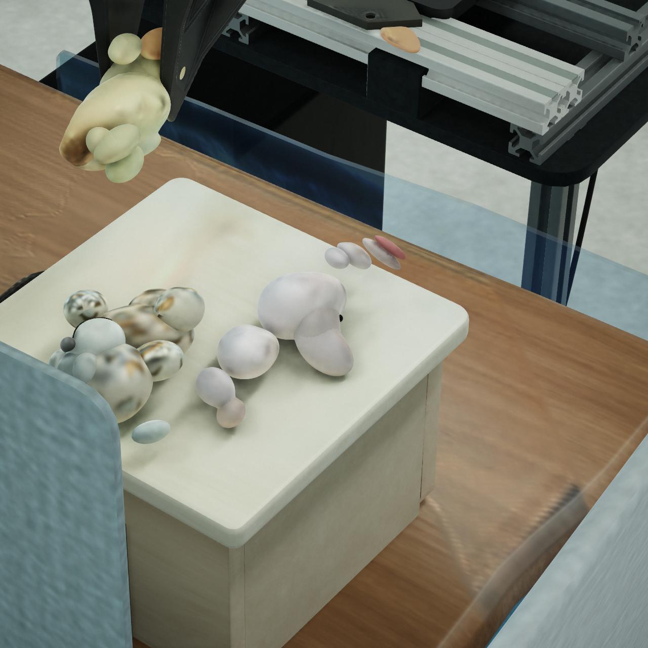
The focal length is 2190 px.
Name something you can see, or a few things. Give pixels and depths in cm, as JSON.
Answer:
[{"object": "pale yellow plush toy", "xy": [130, 88], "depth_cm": 79.9}, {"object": "pale pink plush toy", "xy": [292, 304], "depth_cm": 79.7}, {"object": "spotted plush toy", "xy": [131, 361], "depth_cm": 76.9}]

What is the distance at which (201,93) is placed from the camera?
145.5cm

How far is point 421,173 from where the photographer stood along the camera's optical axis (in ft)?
7.172

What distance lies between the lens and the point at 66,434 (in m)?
0.541

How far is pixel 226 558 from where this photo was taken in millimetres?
773

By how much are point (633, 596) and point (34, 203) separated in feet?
1.498

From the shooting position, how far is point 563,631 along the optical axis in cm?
59.2

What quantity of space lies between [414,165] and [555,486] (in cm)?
130.5

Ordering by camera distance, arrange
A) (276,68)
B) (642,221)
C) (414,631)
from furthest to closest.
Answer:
(642,221) → (276,68) → (414,631)

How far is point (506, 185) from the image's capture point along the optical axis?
85.57 inches

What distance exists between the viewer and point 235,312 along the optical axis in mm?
835

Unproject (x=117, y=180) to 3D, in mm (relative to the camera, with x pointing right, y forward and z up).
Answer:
(-75, 793, 52)

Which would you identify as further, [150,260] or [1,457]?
[150,260]

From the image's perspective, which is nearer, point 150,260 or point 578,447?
point 150,260

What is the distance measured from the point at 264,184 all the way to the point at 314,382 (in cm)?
27.8

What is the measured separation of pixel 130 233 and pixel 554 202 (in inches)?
13.06

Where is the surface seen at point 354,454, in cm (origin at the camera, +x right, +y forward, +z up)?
(1.1, 82.2, -4.9)

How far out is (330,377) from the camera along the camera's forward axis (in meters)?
0.807
